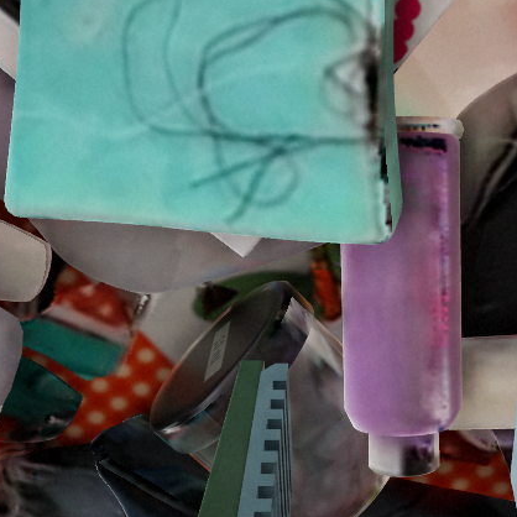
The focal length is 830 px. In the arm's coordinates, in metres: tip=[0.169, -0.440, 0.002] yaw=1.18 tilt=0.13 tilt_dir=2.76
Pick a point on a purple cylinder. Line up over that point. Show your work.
Purple cylinder: at (391, 375)
Going straight down, the gripper lands at: (394, 337)
Gap right in the picture: about 0.000 m
Gap up in the picture: about -0.007 m
Picture right, in the arm's axes = (cos(yaw), sin(yaw)) = (cos(1.18), sin(1.18)) = (0.381, 0.925)
Picture up, in the arm's axes = (-sin(yaw), cos(yaw)) = (-0.925, 0.381)
Move = gap right * picture right + gap up * picture up = 0.000 * (0.381, 0.925) + (-0.007) * (-0.925, 0.381) = (0.006, -0.003) m
New position = tip + move = (0.169, -0.440) + (0.006, -0.003) = (0.175, -0.443) m
Distance to move = sqrt(0.006^2 + (-0.003)^2) = 0.007 m
Lined up to begin with (within 0.02 m)? 0.007 < 0.02, so yes
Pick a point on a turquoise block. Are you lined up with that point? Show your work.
Turquoise block: at (207, 113)
Going straight down, the gripper lands at: (394, 337)
Gap right in the picture: about -0.032 m
Gap up in the picture: about 0.045 m
Picture right, in the arm's axes = (cos(yaw), sin(yaw)) = (cos(1.18), sin(1.18)) = (0.381, 0.925)
Picture up, in the arm's axes = (-sin(yaw), cos(yaw)) = (-0.925, 0.381)
Move = gap right * picture right + gap up * picture up = -0.032 * (0.381, 0.925) + 0.045 * (-0.925, 0.381) = (-0.054, -0.012) m
New position = tip + move = (0.169, -0.440) + (-0.054, -0.012) = (0.115, -0.452) m
Distance to move = sqrt((-0.054)^2 + (-0.012)^2) = 0.055 m
Lined up (within 0.02 m)? 0.055 >= 0.02, so no
